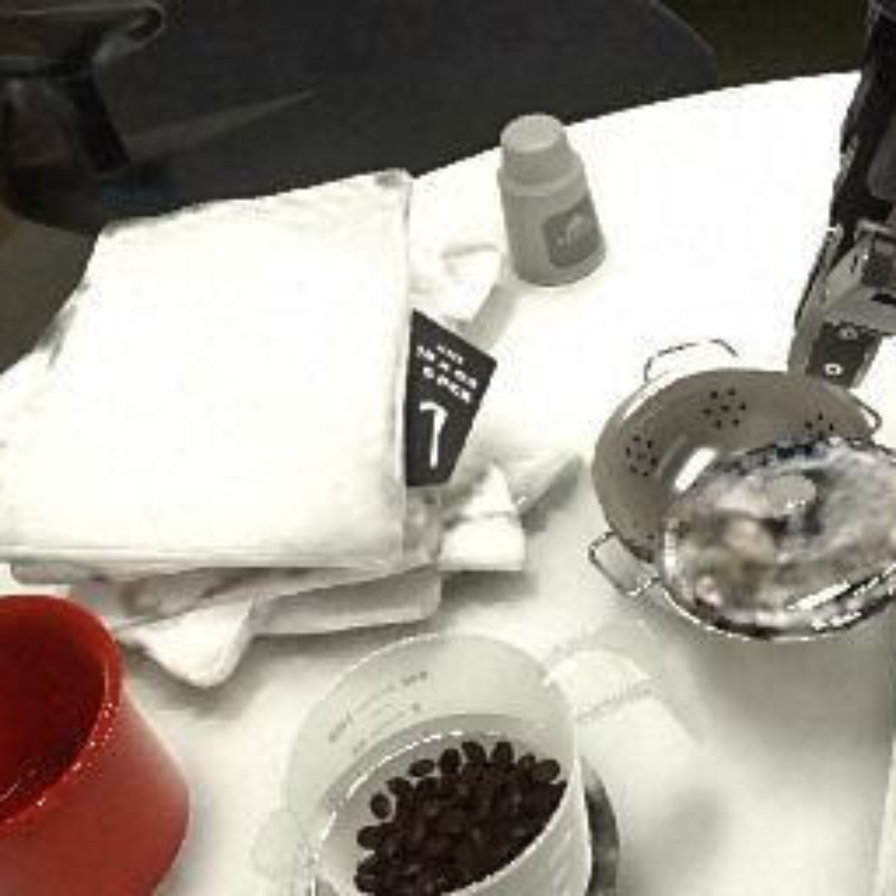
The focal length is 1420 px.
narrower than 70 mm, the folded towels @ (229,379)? No
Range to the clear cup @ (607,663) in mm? 413 mm
